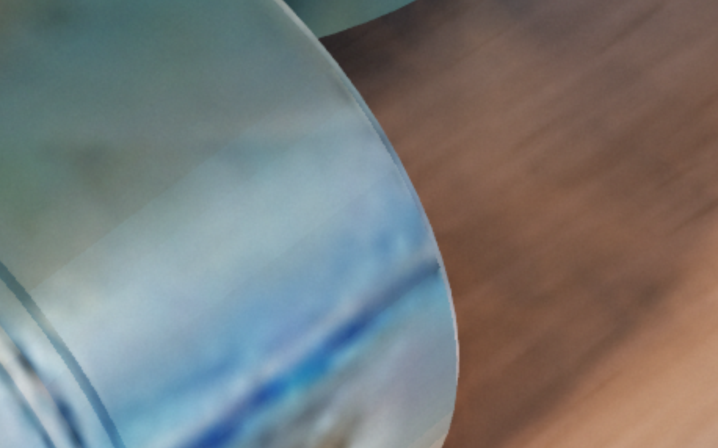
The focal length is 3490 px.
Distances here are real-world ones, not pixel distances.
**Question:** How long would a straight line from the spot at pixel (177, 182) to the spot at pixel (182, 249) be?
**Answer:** 0.6 centimetres

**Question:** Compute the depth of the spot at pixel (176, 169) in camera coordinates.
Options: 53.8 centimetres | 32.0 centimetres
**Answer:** 32.0 centimetres

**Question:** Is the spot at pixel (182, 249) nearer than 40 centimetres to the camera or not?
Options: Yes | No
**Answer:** Yes

